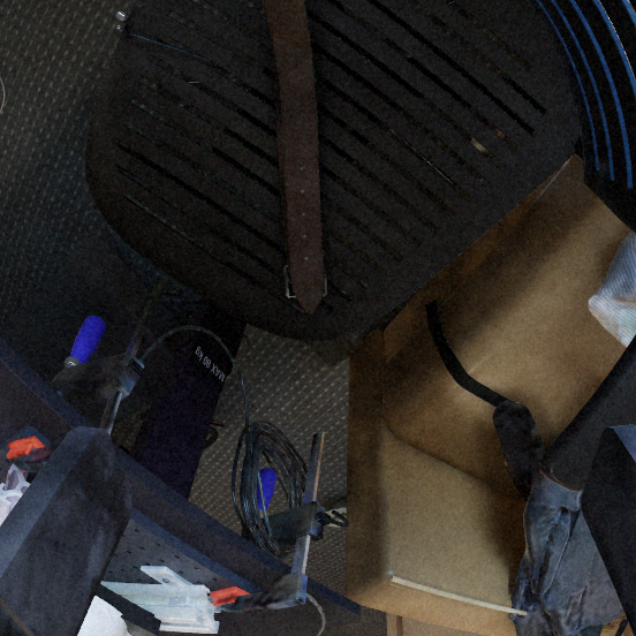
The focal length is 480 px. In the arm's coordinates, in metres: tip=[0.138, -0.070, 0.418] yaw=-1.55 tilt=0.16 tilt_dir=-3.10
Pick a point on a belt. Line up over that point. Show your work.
Belt: at (289, 81)
Spot straight below the gripper: (359, 100)
Offset right in the image ≈ -0.072 m
Offset up in the image ≈ 0.024 m
Image right, in the arm's axes = (cos(yaw), sin(yaw)) = (cos(-1.55), sin(-1.55)) = (0.021, -1.000)
Image up, in the arm's axes = (-sin(yaw), cos(yaw)) = (1.000, 0.021)
Move = offset right · image right + offset up · image up = -0.072 · (0.021, -1.000) + 0.024 · (1.000, 0.021) = (0.022, 0.073) m
New position = tip + move = (0.138, -0.070) + (0.022, 0.073) = (0.160, 0.003) m
Length of the move = √(0.022² + 0.073²) = 0.076 m
Lined up before moving (within 0.02 m)? 0.076 ≥ 0.02, so no
